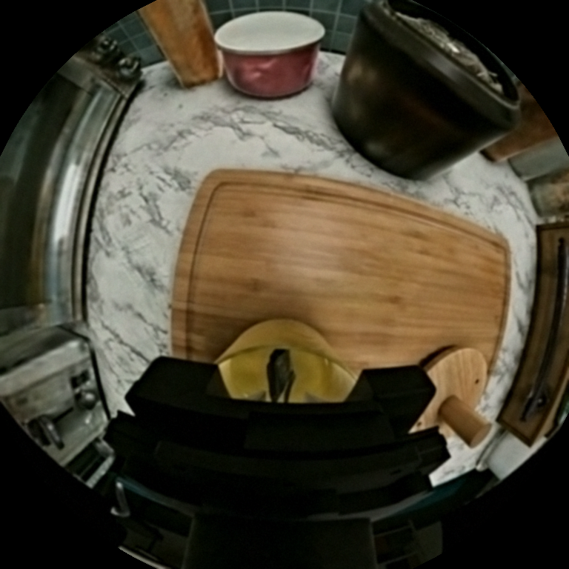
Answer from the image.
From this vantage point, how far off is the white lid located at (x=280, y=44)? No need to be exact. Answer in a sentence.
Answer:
The white lid located at (x=280, y=44) lies at roughly 11 centimetres from the camera.
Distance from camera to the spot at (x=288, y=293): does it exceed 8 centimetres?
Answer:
Yes
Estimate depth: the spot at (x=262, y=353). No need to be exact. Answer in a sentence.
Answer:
The camera is separated from the spot at (x=262, y=353) by 18 centimetres.
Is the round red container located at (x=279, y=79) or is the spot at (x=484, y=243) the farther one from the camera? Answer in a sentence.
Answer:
From the camera's viewpoint, the farther of the round red container located at (x=279, y=79) and the spot at (x=484, y=243) is the spot at (x=484, y=243).
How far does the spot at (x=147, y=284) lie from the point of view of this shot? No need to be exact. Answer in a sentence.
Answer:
In camera coordinates, the spot at (x=147, y=284) has a depth of 20 centimetres.
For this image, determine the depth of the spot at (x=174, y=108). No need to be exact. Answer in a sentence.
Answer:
Along the camera's viewing axis, the spot at (x=174, y=108) is 19 centimetres out.
